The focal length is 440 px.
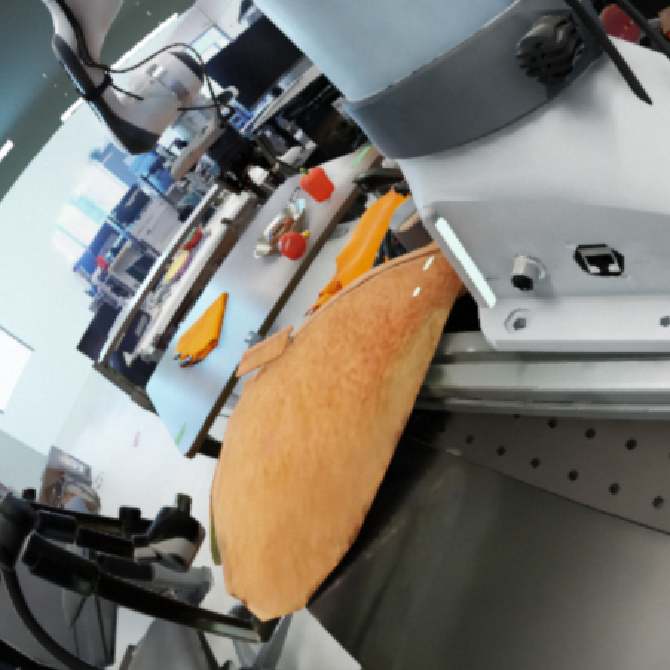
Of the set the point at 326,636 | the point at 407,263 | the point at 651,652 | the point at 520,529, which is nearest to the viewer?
the point at 651,652

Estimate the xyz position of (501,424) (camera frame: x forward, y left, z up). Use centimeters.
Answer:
(25.4, -10.2, -5.6)

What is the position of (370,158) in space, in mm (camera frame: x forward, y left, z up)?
(735, -57, 313)

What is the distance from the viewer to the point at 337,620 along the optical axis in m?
0.27

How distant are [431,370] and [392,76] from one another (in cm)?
17.4

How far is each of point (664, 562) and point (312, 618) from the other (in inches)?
49.44

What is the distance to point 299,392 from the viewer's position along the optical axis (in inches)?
11.80

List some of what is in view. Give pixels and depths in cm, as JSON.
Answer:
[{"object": "light orange sheet", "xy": [280, 440], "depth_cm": 30.3}, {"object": "orange folded cloth", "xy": [195, 348], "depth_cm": 77.8}]

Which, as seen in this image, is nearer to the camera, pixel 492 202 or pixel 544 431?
pixel 492 202

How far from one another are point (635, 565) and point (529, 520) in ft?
0.22

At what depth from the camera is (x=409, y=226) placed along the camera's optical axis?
323 millimetres

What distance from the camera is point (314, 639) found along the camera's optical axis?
108.3 cm

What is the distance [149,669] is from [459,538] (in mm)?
1090

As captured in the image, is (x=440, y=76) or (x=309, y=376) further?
(x=309, y=376)

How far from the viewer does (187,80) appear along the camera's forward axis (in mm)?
575

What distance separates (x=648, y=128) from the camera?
117 mm

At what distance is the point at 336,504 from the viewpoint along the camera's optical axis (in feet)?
0.93

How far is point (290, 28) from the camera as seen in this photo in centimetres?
15.4
